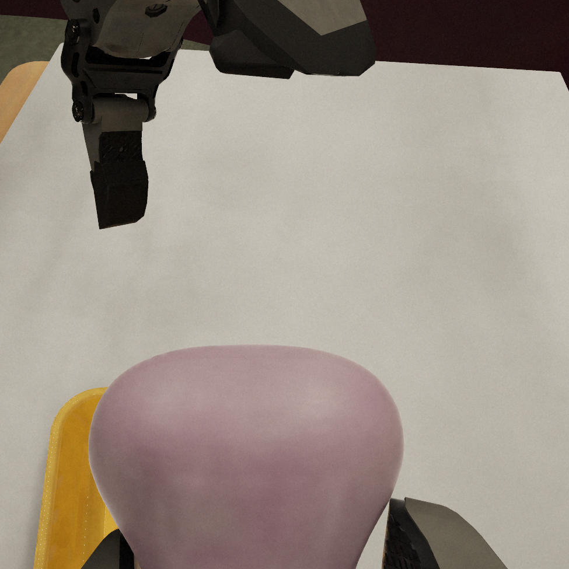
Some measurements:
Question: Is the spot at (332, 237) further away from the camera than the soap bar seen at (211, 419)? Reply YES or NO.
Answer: YES

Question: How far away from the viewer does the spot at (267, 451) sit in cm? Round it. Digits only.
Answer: 9

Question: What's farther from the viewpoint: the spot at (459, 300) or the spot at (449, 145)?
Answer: spot at (449, 145)

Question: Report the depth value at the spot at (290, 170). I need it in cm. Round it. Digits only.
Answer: 49

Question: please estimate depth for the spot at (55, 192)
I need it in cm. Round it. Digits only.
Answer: 47

